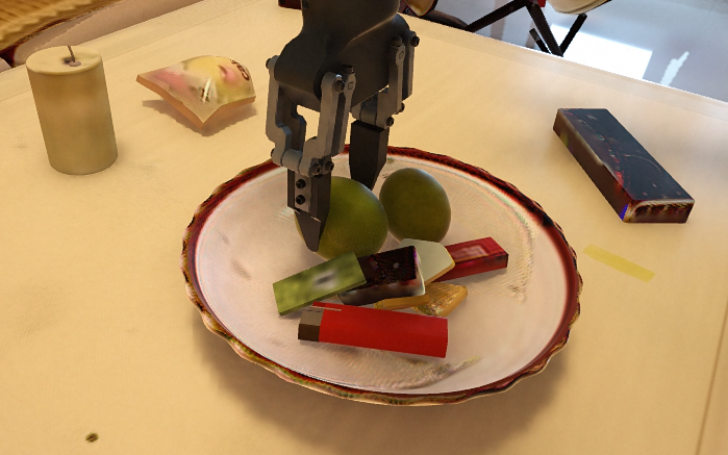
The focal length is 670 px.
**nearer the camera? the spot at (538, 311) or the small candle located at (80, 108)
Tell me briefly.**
The spot at (538, 311) sits closer.

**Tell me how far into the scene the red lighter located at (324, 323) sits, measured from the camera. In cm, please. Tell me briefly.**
It's roughly 35.1 cm from the lens.

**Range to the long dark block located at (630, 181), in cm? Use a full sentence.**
The camera is 51.7 cm from the long dark block located at (630, 181).

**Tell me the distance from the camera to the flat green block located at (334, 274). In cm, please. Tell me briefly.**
Roughly 37.8 cm.

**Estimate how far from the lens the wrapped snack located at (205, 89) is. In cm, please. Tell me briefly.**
It's roughly 56.1 cm from the lens.

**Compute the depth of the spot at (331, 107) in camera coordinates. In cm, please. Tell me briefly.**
About 31.6 cm from the camera.

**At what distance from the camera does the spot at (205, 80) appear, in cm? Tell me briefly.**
56.4 cm.

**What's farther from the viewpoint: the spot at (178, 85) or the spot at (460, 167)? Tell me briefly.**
The spot at (178, 85) is the farther one.

